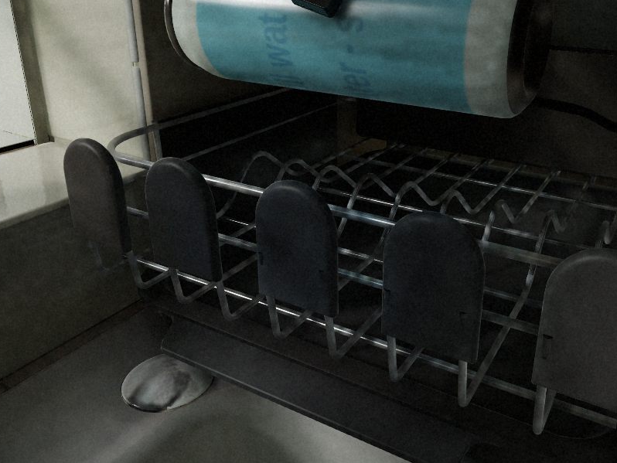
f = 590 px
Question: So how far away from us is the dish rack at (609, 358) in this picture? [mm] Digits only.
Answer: 187

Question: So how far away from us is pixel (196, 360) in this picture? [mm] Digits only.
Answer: 327

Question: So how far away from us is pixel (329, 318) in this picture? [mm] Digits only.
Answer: 256

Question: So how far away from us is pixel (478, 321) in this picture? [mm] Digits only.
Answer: 213

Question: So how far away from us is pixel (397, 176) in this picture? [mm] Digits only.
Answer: 579

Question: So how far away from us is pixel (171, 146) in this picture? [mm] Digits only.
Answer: 392

